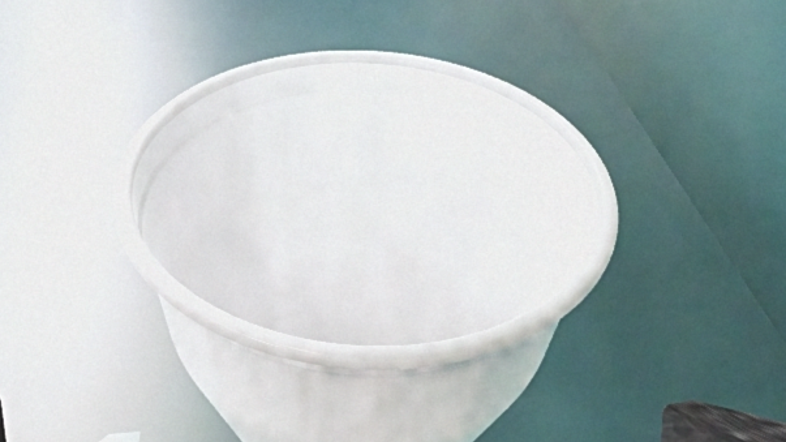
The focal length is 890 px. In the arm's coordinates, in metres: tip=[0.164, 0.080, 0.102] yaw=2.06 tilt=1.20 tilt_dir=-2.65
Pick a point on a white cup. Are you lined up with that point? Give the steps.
White cup: pixel (323, 207)
Where the gripper would land if lowered straight down: below the picture
Gap right in the picture ≈ 0.001 m
Gap up in the picture ≈ 0.087 m
Picture right, in the arm's axes = (cos(yaw), sin(yaw)) = (cos(2.06), sin(2.06)) = (-0.470, 0.883)
Picture up, in the arm's axes = (-sin(yaw), cos(yaw)) = (-0.883, -0.470)
Move = gap right × picture right + gap up × picture up = 0.001 × (-0.470, 0.883) + 0.087 × (-0.883, -0.470) = (-0.077, -0.040) m
New position = tip + move = (0.164, 0.080) + (-0.077, -0.040) = (0.087, 0.040) m
Length of the move = √((-0.077)² + (-0.040)²) = 0.087 m
Lined up (within 0.02 m)? 0.087 ≥ 0.02, so no
